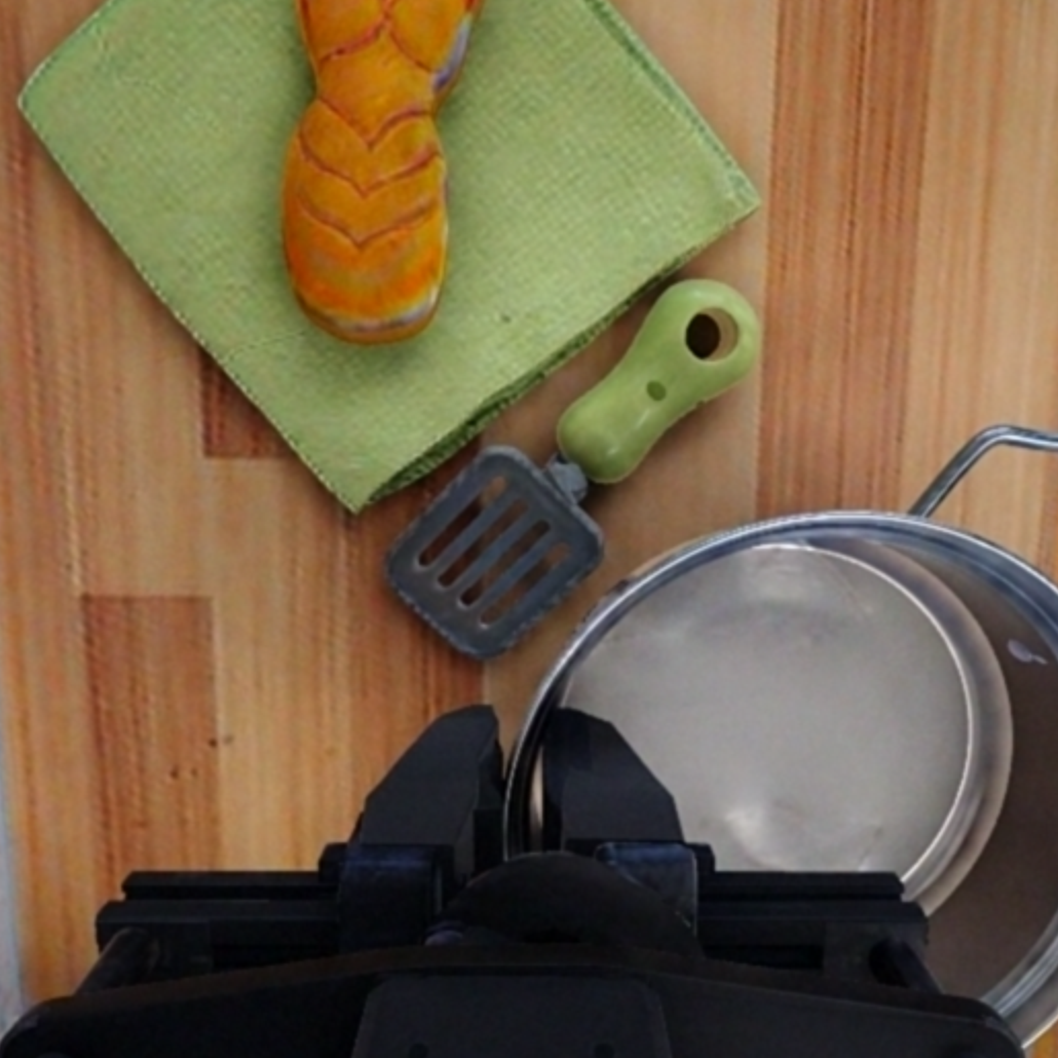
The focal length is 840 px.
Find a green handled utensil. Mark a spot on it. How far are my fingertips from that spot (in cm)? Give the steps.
Where the fingertips would meet: at (524, 774), depth: about 14.9 cm
Green handled utensil: at (644, 389), depth: about 16.5 cm
Forward = object depth - fingertip depth = 16.5 - 14.9 = 1.6 cm
Right of the fingertips: about 2.3 cm
Down from the fingertips: about -7.0 cm
Distance = sqrt(forward^2 + right^2 + down^2) = sqrt(1.6^2 + 2.3^2 + (-7.0)^2) = 7.5 cm
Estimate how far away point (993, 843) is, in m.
0.158
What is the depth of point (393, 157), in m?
0.150
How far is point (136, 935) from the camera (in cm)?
10.1
